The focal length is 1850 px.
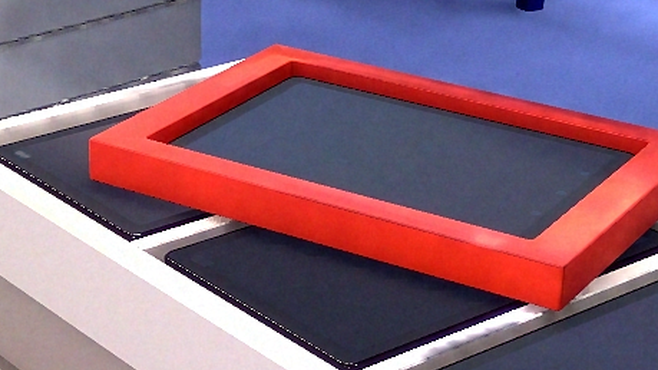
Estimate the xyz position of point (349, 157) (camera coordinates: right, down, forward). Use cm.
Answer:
(1.2, -1.6, 108.0)

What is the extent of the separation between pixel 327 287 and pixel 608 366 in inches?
6.17

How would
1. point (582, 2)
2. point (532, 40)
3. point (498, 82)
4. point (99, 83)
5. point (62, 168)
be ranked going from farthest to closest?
1. point (582, 2)
2. point (532, 40)
3. point (498, 82)
4. point (99, 83)
5. point (62, 168)

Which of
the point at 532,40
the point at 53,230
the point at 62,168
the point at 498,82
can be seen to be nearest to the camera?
the point at 53,230

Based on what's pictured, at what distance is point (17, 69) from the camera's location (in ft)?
5.338

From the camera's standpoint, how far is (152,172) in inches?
41.53

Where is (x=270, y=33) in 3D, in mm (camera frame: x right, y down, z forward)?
(-93, -239, 2928)

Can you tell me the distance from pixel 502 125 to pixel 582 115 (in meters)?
0.049

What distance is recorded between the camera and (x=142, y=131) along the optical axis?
3.557 feet

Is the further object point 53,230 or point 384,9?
point 384,9

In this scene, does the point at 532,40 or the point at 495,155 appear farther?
the point at 532,40

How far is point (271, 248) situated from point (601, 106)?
5.629ft

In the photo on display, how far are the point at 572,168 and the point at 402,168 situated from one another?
99 mm

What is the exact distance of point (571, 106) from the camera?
266.5cm

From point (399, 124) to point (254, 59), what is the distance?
12.5cm

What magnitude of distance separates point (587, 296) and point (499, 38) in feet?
6.549

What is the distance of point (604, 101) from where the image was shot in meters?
2.689

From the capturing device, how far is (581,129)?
1.111 m

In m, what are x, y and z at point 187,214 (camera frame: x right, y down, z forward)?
(-0.081, 0.017, 1.049)

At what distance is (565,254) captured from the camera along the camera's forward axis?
94.6 centimetres

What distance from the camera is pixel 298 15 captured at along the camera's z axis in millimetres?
3017

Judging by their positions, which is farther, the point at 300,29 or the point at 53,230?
the point at 300,29

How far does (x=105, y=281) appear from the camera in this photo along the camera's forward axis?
1.004m
